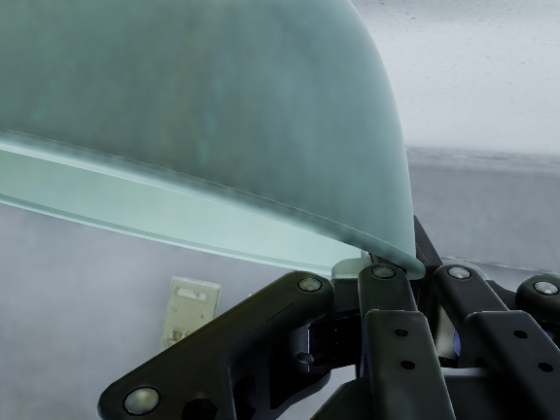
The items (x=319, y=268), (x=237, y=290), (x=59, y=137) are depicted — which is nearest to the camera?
(x=59, y=137)

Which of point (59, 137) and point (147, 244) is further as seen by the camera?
point (147, 244)

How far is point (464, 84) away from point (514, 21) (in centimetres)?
8.7

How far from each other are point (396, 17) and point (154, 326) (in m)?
0.504

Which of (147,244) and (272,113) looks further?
(147,244)

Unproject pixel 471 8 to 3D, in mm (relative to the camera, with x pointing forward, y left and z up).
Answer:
(265, -98, 103)

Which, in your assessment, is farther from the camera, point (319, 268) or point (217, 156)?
point (319, 268)

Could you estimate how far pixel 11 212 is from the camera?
80.3cm

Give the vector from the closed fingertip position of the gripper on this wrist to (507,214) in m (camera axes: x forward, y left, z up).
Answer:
(0.331, -0.184, 0.005)

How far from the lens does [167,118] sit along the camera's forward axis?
0.082 metres

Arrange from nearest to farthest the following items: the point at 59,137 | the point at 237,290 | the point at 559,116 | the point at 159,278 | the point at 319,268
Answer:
the point at 59,137 → the point at 319,268 → the point at 559,116 → the point at 237,290 → the point at 159,278

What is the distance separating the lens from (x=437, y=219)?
527 mm

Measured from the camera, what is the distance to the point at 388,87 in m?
0.128

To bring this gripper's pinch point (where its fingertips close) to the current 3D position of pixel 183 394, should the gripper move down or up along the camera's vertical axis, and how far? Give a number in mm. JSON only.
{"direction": "down", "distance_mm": 21}

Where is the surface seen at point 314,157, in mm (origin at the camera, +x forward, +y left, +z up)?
(94, -6, 10)

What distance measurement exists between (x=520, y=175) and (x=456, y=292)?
435 mm

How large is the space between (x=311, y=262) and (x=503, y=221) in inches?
14.01

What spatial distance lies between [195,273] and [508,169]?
0.378 m

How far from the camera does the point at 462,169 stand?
526 mm

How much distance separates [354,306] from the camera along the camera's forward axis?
122mm

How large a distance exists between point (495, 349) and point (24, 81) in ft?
0.296

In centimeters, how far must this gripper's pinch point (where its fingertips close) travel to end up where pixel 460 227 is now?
37.5

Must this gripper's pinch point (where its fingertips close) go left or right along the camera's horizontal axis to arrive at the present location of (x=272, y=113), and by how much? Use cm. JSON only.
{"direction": "left", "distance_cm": 3.6}

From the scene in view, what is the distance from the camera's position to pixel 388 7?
0.279m

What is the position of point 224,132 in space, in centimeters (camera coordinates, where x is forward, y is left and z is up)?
(8.5, 0.9, 1.3)

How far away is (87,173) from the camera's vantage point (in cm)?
22.0

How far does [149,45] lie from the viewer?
0.279 ft
